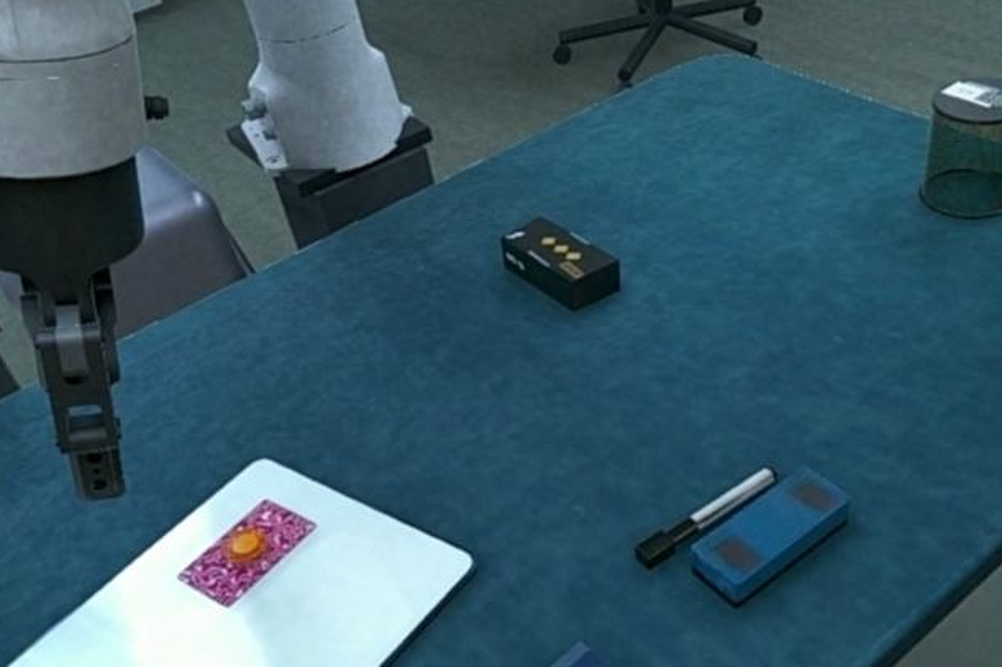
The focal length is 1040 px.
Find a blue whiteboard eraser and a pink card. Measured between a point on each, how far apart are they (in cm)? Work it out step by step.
Blue whiteboard eraser: pixel (794, 521), depth ≈ 67.1 cm
Pink card: pixel (215, 585), depth ≈ 71.8 cm
Difference across the image ≈ 39.0 cm
Depth difference = 71.8 − 67.1 = 4.7 cm
Total distance = √(difference across the image² + depth difference²) = √(39.0² + 4.7²) = 39.3 cm
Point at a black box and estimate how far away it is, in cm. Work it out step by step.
Position in the image: (584, 281)
Edges: (543, 293), (575, 236)
Size in the image = √((575 − 543)² + (293 − 236)²) = 65 px
Physical size ≈ 5.9 cm
Distance from the camera = focal length × physical size ÷ size in the image = 1040 × 5.9 ÷ 65 = 94.4 cm
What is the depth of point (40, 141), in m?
0.407
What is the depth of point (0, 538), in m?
0.796
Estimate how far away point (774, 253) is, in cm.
93.9
